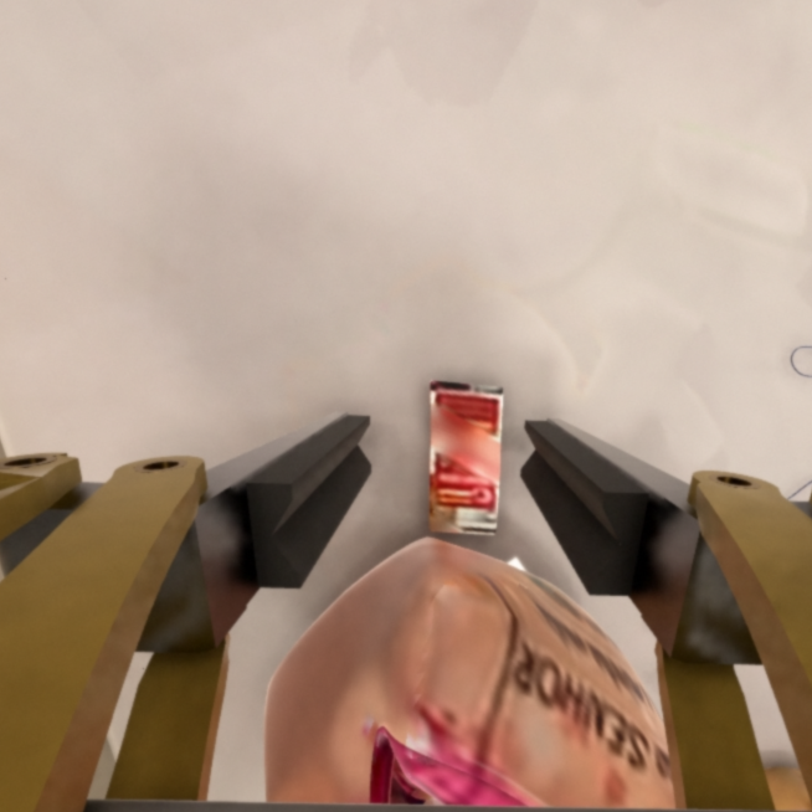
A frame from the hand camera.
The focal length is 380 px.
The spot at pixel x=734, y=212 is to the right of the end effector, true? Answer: Yep.
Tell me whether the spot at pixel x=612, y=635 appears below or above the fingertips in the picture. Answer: Below.
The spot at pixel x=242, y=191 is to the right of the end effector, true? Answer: Nope.
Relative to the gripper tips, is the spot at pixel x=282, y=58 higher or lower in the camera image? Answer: Higher.
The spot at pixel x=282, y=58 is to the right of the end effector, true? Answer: Nope.
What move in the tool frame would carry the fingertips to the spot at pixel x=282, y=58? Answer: Left: 6.6 cm / up: 14.4 cm / forward: 5.9 cm.
